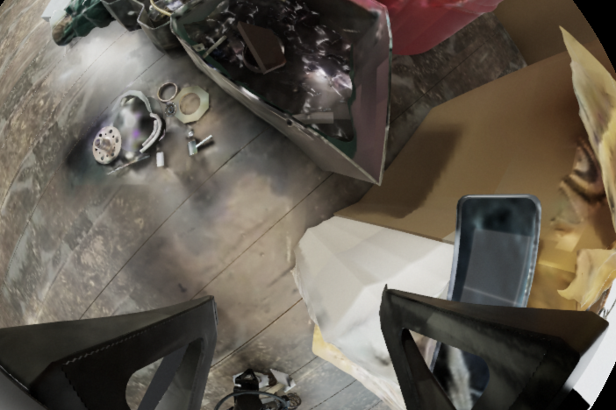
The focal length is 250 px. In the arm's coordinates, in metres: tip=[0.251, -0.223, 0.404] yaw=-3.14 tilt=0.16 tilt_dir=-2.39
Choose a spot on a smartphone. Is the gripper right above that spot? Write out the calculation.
Smartphone: at (503, 259)
Going straight down, the gripper lands at: (265, 210)
Gap right in the picture: about 0.139 m
Gap up in the picture: about 0.004 m
Picture right, in the arm's axes = (cos(yaw), sin(yaw)) = (cos(-3.14), sin(-3.14)) = (-1.000, -0.002)
Picture up, in the arm's axes = (-sin(yaw), cos(yaw)) = (0.002, -1.000)
Move = gap right * picture right + gap up * picture up = 0.139 * (-1.000, -0.002) + 0.004 * (0.002, -1.000) = (-0.139, -0.004) m
New position = tip + move = (0.251, -0.223) + (-0.139, -0.004) = (0.112, -0.227) m
Length of the move = sqrt((-0.139)^2 + (-0.004)^2) = 0.139 m
Lined up (within 0.02 m)? 0.139 >= 0.02, so no
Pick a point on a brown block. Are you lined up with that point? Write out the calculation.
Brown block: at (265, 58)
Going straight down, the gripper lands at: (265, 210)
Gap right in the picture: about -0.009 m
Gap up in the picture: about 0.280 m
Picture right, in the arm's axes = (cos(yaw), sin(yaw)) = (cos(-3.14), sin(-3.14)) = (-1.000, -0.002)
Picture up, in the arm's axes = (-sin(yaw), cos(yaw)) = (0.002, -1.000)
Move = gap right * picture right + gap up * picture up = -0.009 * (-1.000, -0.002) + 0.280 * (0.002, -1.000) = (0.010, -0.280) m
New position = tip + move = (0.251, -0.223) + (0.010, -0.280) = (0.261, -0.503) m
Length of the move = sqrt(0.010^2 + (-0.280)^2) = 0.280 m
Lined up (within 0.02 m)? 0.280 >= 0.02, so no
